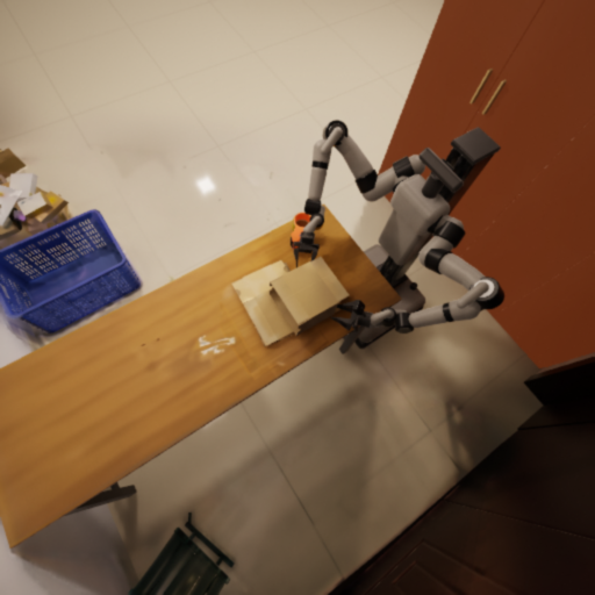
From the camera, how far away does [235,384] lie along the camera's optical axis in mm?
1312

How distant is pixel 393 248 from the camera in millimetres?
1619

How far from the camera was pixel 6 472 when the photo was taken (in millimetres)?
1155

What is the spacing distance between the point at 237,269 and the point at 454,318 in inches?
32.94

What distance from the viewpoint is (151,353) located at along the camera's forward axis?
4.376ft

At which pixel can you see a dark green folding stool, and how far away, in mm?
[180,579], 1466 mm

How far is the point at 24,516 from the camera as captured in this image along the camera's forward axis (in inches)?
43.79

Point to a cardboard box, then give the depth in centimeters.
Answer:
(315, 299), 133.9 centimeters

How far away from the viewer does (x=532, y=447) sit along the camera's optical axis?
1743 millimetres

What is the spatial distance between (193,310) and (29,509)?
78.6cm

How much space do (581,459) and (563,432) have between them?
32.5 centimetres

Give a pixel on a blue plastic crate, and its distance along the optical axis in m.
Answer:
(90, 280), 1.897 m

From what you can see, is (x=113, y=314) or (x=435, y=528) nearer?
(x=113, y=314)

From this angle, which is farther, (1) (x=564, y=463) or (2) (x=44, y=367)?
(1) (x=564, y=463)

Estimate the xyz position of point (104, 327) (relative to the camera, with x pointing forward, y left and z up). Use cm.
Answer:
(136.1, 72.0, -11.0)

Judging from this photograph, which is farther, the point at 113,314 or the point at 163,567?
the point at 163,567

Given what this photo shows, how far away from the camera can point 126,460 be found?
1191 mm

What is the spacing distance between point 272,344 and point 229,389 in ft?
0.739

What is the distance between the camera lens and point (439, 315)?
1.204m

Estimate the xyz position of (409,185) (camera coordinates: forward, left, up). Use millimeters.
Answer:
(1332, -408, 408)
